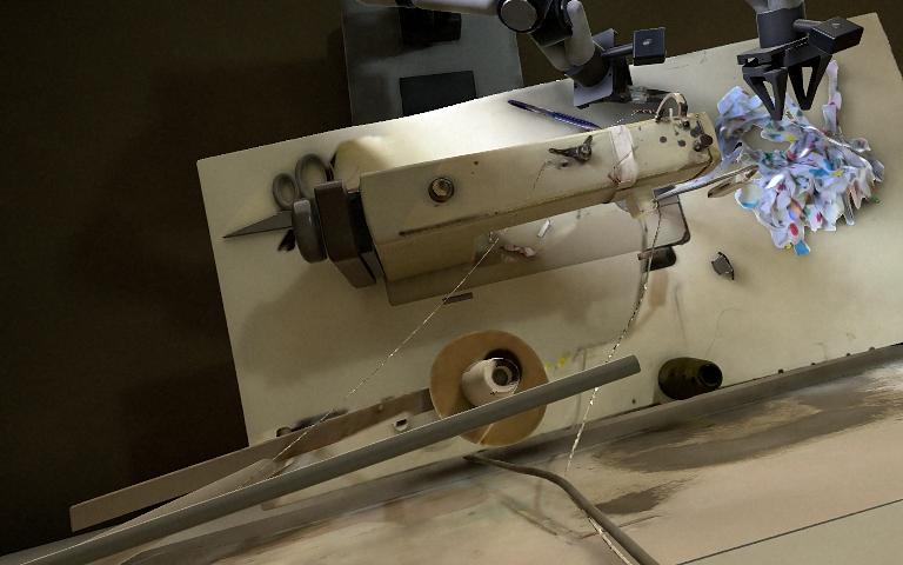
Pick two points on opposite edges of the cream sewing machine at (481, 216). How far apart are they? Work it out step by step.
Physical span ≈ 47.9 cm
Endpoints: (328, 256), (720, 155)
Span in pixels = √((720 - 328)² + (256 - 155)²) = 405 px
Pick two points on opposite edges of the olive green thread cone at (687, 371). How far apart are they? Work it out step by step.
Physical span ≈ 5.4 cm
Endpoints: (683, 356), (695, 395)
Span in pixels = √((695 - 683)² + (395 - 356)²) = 41 px
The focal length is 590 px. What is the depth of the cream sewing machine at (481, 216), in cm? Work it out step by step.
Depth = focal length · physical span / span in pixels = 590 · 47.9 / 405 = 69.8 cm
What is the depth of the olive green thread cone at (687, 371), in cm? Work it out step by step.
Depth = focal length · physical span / span in pixels = 590 · 5.4 / 41 = 77.7 cm
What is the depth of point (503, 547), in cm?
51.0
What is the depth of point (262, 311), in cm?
88.1
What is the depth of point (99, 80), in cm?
176.4
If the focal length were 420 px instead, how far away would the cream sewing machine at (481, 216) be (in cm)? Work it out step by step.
Depth = focal length · physical span / span in pixels = 420 · 47.9 / 405 = 49.7 cm
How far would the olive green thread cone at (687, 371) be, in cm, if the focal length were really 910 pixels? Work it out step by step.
Depth = focal length · physical span / span in pixels = 910 · 5.4 / 41 = 119.9 cm
